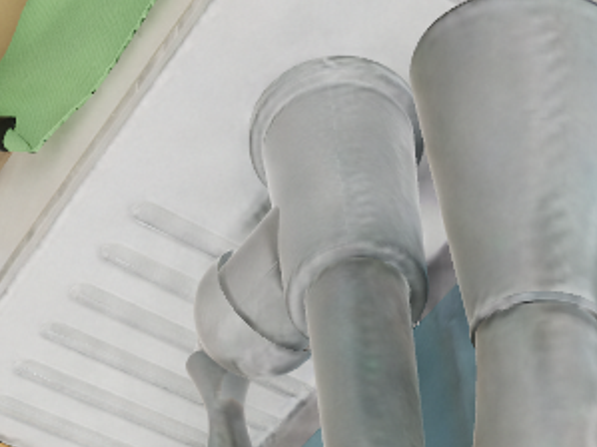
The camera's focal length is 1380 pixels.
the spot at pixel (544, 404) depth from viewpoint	19.3 cm
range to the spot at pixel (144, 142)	39.8 cm
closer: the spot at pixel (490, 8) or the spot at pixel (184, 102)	The spot at pixel (490, 8)
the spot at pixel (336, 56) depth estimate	38.2 cm
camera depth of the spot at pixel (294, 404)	46.3 cm
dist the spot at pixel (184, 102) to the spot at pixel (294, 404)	12.3 cm
